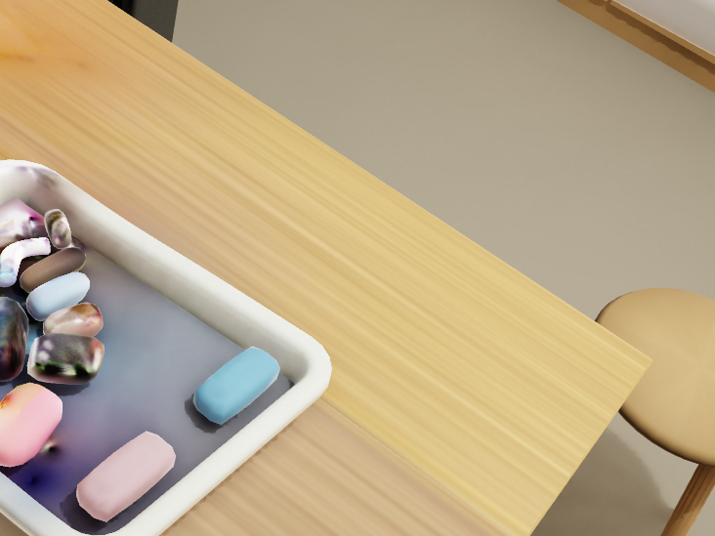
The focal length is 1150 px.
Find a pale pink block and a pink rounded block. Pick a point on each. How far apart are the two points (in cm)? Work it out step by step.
Pale pink block: pixel (115, 487), depth ≈ 76.3 cm
Pink rounded block: pixel (20, 440), depth ≈ 76.6 cm
Difference in the image plane ≈ 7.1 cm
Depth difference = 76.6 - 76.3 = 0.3 cm
Total distance = √(difference in the image plane² + depth difference²) = √(7.1² + 0.3²) = 7.1 cm
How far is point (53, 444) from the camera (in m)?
0.801
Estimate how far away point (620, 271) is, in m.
2.388
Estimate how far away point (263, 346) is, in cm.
91.2
